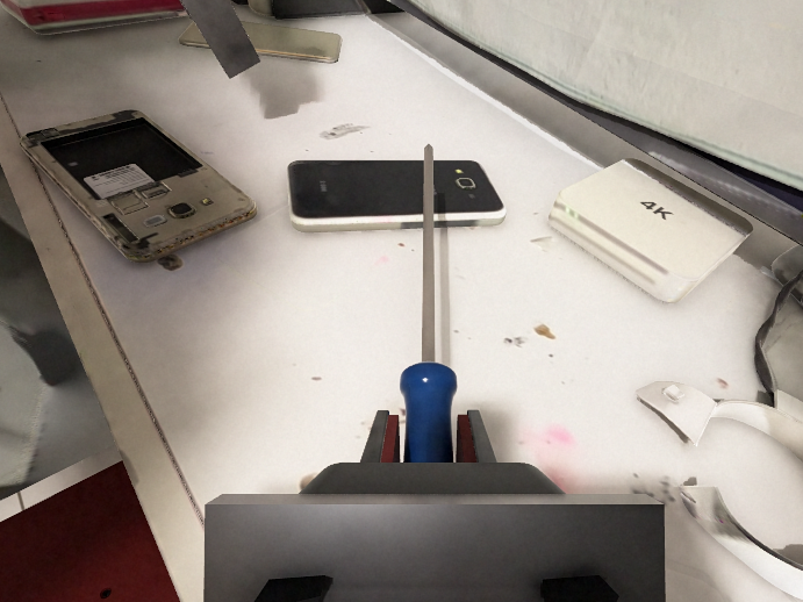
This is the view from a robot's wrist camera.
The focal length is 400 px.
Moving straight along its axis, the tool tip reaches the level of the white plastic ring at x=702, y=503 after 0.028 m.
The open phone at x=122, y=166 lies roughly 0.283 m from the fingertips.
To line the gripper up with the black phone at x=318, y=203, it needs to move 0.068 m to the left.
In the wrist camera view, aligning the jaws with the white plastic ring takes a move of 0.114 m to the right and 0.048 m down.
